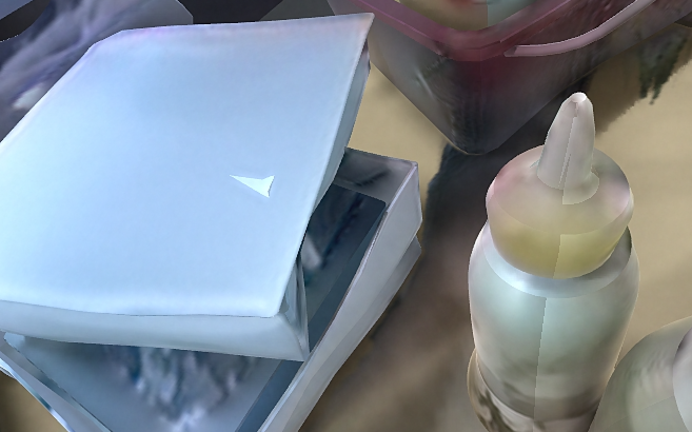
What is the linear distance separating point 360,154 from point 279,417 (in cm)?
9.4

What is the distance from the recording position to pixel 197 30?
213mm

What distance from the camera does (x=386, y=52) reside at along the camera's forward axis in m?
0.29

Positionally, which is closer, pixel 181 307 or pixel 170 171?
pixel 181 307

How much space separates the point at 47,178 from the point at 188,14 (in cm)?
11.6

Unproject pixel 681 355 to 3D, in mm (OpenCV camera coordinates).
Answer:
(62, 26, 97)

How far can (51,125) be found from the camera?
18.3cm

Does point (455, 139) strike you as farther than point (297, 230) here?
Yes

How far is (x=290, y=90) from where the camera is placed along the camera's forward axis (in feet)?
0.56

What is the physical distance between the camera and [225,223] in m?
0.14

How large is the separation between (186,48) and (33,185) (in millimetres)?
79

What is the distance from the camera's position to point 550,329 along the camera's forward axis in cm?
12.2

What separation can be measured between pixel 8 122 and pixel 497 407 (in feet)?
0.76

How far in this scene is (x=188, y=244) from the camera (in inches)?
5.38

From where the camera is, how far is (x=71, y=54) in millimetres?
220

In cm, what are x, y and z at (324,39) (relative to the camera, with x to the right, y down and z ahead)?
(-0.8, -6.3, 18.6)

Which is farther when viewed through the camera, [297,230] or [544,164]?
[297,230]
